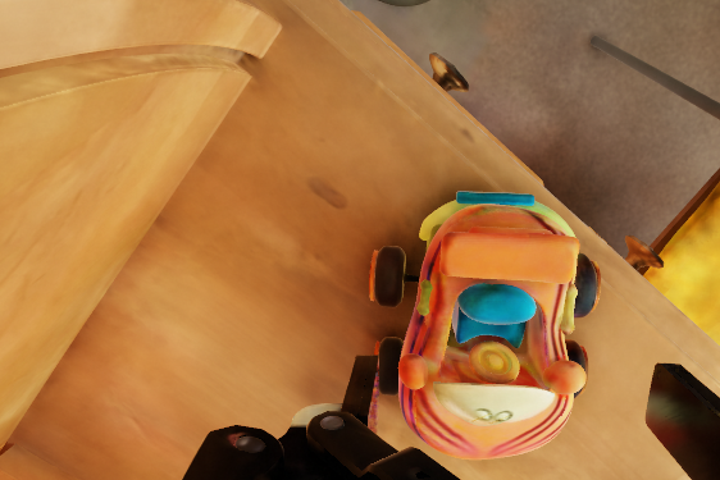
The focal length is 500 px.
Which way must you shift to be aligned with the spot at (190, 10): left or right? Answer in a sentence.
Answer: From the hand's current position, the spot at (190, 10) is to the left.
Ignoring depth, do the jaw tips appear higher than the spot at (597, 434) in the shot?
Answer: Yes.
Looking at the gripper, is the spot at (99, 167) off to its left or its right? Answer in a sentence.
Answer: To grasp the spot at (99, 167), the jaws have to slide left.
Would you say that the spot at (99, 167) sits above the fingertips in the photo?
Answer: Yes.
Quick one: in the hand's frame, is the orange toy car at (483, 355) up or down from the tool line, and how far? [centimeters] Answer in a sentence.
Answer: In the gripper frame, the vertical correction needed to align with the orange toy car at (483, 355) is 1.2 centimeters down.
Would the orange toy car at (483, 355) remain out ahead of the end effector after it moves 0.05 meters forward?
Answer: No
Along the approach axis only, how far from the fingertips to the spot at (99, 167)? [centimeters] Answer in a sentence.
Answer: Along where the gripper points, the separation between its tips and the spot at (99, 167) is 0.6 centimeters.
